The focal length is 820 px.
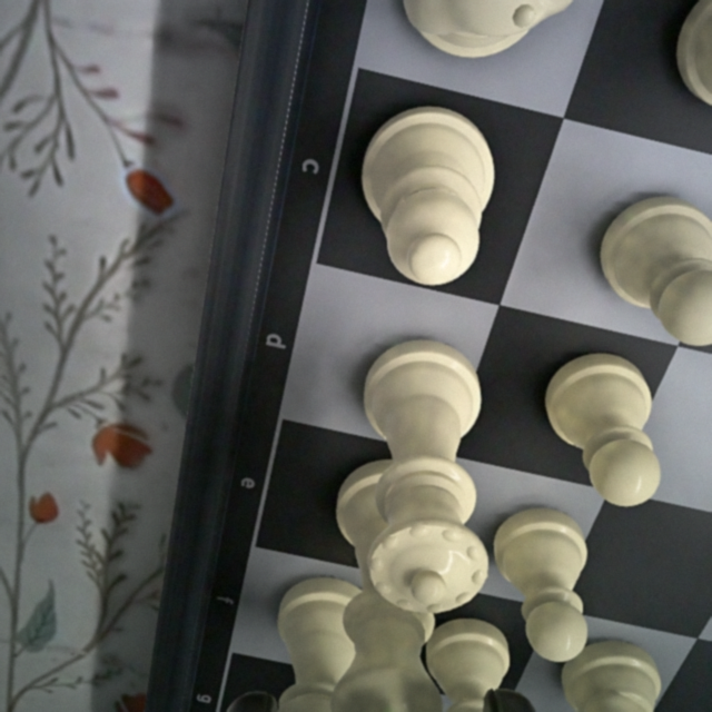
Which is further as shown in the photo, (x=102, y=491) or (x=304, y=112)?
(x=102, y=491)

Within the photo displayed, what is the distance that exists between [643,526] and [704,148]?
63mm

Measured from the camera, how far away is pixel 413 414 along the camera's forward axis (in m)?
0.11

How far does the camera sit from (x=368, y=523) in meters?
0.13

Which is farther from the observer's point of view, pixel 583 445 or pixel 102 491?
pixel 102 491

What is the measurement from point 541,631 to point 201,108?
3.72 inches

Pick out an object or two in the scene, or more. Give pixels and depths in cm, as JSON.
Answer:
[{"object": "white chess bishop", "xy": [428, 178], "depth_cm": 9.1}, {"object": "white chess pawn", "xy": [555, 542], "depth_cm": 13.1}]

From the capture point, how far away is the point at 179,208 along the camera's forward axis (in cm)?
13.6

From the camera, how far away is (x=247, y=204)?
11.1 centimetres

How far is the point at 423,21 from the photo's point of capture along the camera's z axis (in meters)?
0.08

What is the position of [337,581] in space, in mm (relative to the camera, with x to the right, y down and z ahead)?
(-3, 40, 145)

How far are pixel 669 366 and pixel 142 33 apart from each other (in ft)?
0.31

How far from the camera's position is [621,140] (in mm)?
107

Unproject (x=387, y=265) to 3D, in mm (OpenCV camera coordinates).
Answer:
(5, -13, 117)

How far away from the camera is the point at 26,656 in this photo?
19.0 centimetres

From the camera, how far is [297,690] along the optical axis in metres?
0.13

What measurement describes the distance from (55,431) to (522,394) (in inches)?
3.58

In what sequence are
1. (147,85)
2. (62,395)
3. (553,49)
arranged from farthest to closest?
(62,395)
(147,85)
(553,49)
